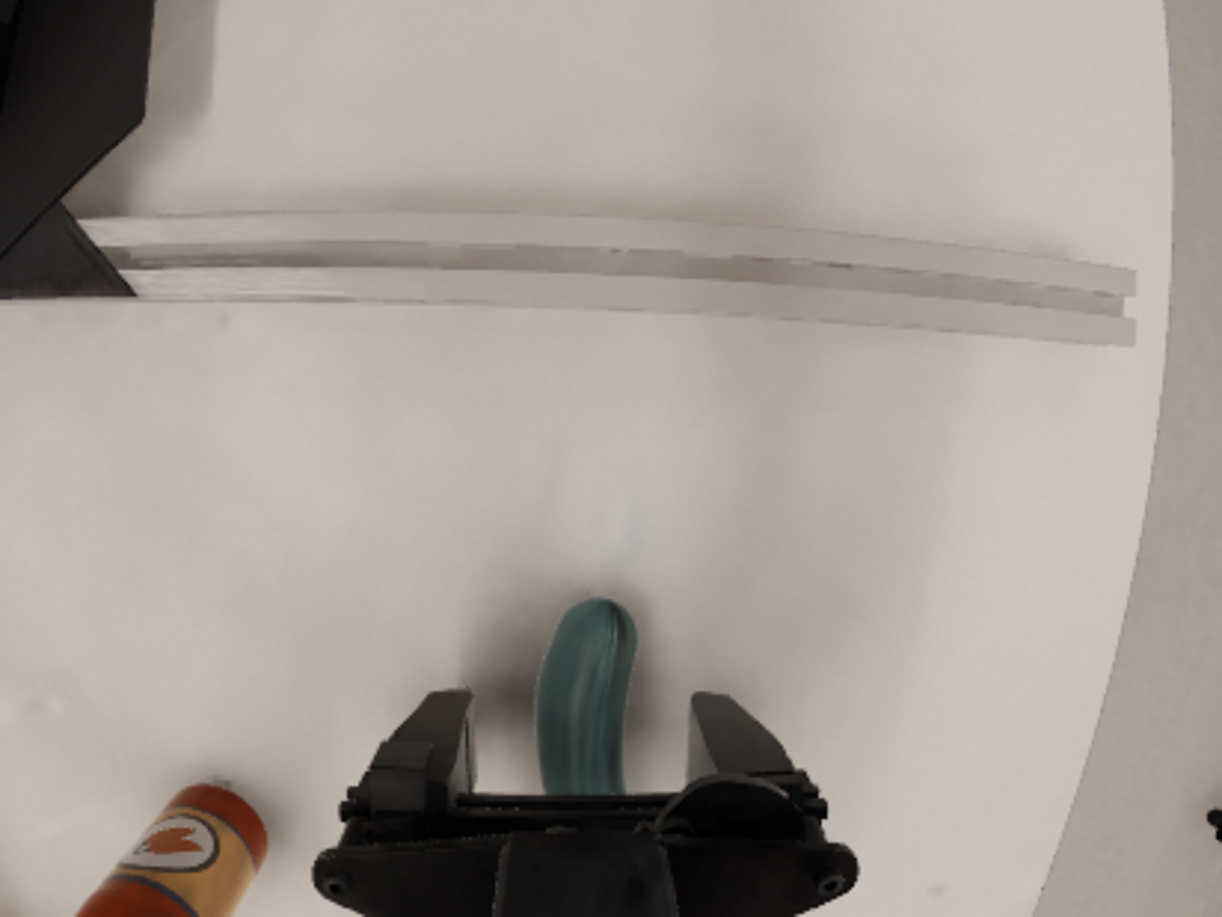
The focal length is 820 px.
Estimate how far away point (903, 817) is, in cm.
21.1
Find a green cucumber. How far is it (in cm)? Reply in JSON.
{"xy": [600, 660], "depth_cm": 18.3}
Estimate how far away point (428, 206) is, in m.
0.196
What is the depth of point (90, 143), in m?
0.169
